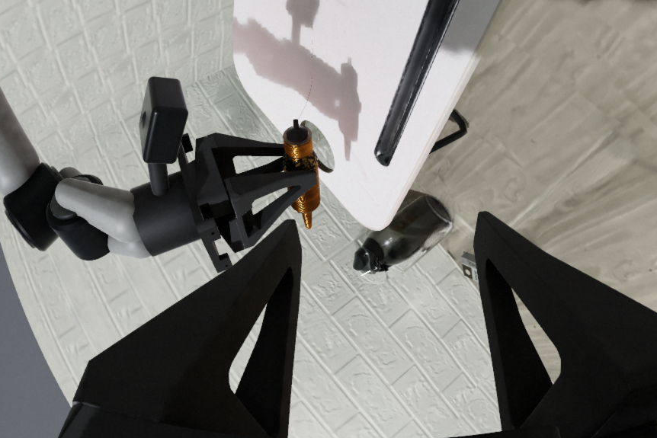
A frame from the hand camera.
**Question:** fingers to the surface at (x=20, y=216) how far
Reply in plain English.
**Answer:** Roughly 12.4 inches.

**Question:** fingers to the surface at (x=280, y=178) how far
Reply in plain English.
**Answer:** Roughly 7.2 inches.

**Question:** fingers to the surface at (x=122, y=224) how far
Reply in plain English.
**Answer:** Roughly 8.7 inches.

